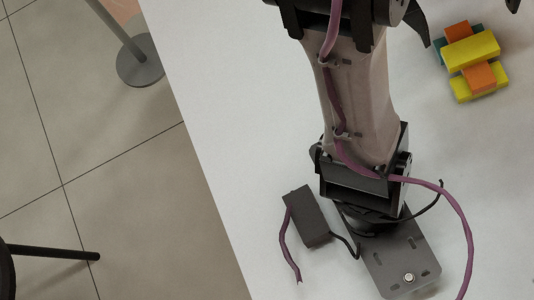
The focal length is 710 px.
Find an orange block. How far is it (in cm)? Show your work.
Location: (474, 77)
Edges: (474, 64), (484, 90)
Size in the image = √((484 − 474)² + (90 − 64)²) = 28 px
Physical size ≈ 3.2 cm
Distance = focal length × physical size ÷ size in the image = 710 × 3.2 ÷ 28 = 81.1 cm
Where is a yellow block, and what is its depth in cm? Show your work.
Location: (486, 44)
Edges: (444, 61), (496, 41)
Size in the image = √((496 − 444)² + (61 − 41)²) = 56 px
Physical size ≈ 6.1 cm
Distance = focal length × physical size ÷ size in the image = 710 × 6.1 ÷ 56 = 77.3 cm
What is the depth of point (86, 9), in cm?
204.0
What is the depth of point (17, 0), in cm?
213.1
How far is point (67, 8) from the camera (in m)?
2.06
